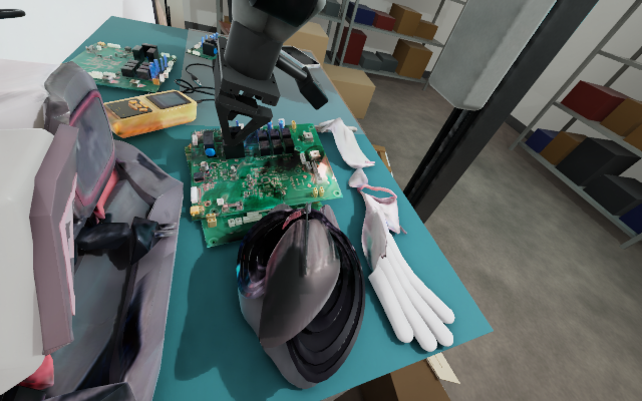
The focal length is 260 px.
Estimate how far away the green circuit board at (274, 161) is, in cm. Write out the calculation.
Physical span ≈ 20.2 cm
Opposite edges: (191, 175), (325, 154)
Span in the image = √((325 − 191)² + (175 − 154)²) = 136 px
Distance = focal length × physical span / span in the image = 260 × 20.2 / 136 = 38.6 cm
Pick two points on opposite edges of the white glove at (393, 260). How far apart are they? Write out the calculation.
Physical span ≈ 24.8 cm
Opposite edges: (358, 187), (436, 348)
Span in the image = √((436 − 358)² + (348 − 187)²) = 179 px
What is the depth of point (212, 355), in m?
0.238
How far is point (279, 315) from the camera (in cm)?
21.6
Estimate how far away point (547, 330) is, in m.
1.237
